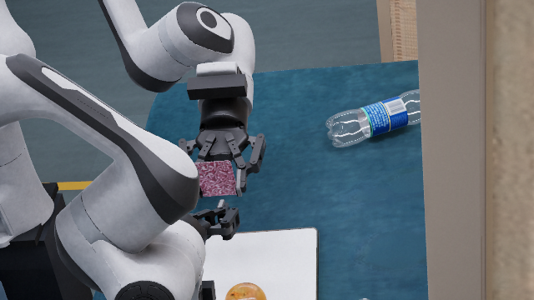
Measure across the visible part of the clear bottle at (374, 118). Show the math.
Actual size ≈ 5.8 cm
Edges: (370, 104), (380, 134)
Size in pixels = √((380 − 370)² + (134 − 104)²) = 32 px
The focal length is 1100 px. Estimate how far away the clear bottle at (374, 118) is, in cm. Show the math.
Depth = focal length × actual size / size in pixels = 1100 × 5.8 / 32 = 199.4 cm
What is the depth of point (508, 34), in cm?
60.8
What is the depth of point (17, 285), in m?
2.00
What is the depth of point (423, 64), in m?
0.61
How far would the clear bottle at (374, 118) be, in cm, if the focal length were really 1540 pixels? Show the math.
Depth = focal length × actual size / size in pixels = 1540 × 5.8 / 32 = 279.1 cm
